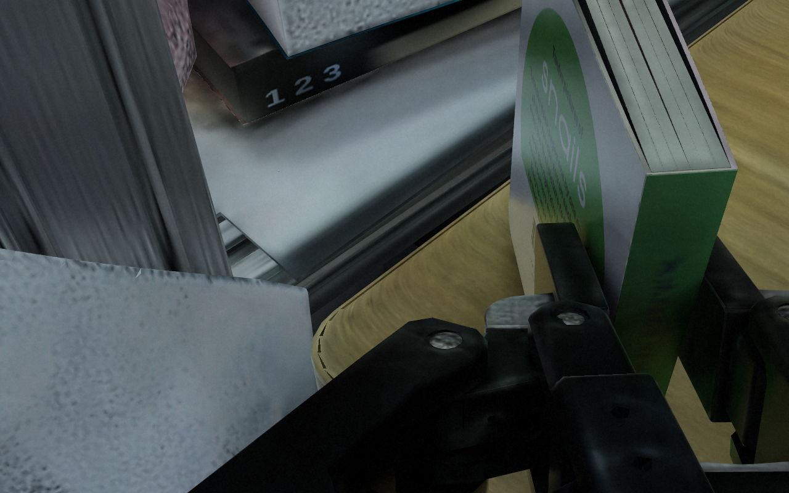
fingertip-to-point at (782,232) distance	11 cm
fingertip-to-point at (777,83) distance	17 cm
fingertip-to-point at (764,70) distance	18 cm
